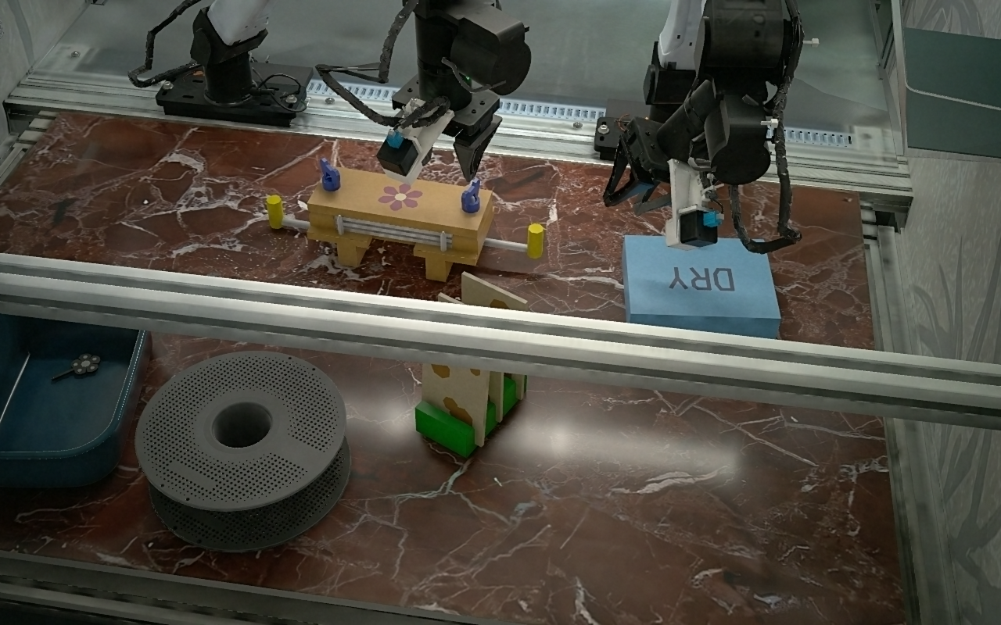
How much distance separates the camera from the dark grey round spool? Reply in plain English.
Roughly 107.1 centimetres from the viewpoint.
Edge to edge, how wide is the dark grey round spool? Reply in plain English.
19.0 centimetres wide.
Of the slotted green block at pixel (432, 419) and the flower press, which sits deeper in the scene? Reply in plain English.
The flower press, I'd say.
